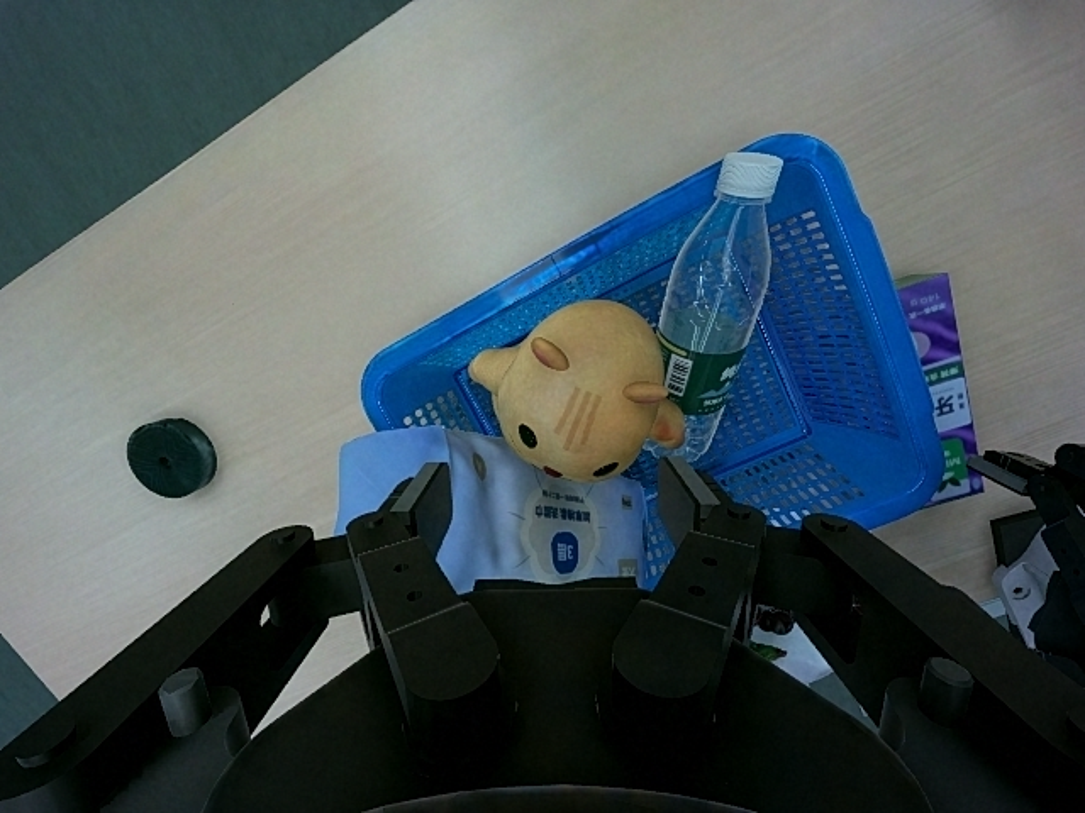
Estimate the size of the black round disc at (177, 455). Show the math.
Actual span ≈ 8.6 cm
Endpoints: (132, 471), (211, 444)
Span in the image = √((211 − 132)² + (471 − 444)²) = 83 px
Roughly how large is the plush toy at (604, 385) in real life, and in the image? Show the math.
Actual span ≈ 9.7 cm
Endpoints: (506, 440), (662, 354)
Span in the image = √((662 − 506)² + (440 − 354)²) = 178 px
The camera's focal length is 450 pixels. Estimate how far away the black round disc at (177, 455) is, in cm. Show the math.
Depth = focal length × actual span / span in the image = 450 × 8.6 / 83 = 46.6 cm
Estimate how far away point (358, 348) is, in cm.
43.0
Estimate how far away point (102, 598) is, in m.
0.54
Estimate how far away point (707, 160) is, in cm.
36.4
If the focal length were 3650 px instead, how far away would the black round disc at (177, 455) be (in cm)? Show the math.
Depth = focal length × actual span / span in the image = 3650 × 8.6 / 83 = 378.2 cm
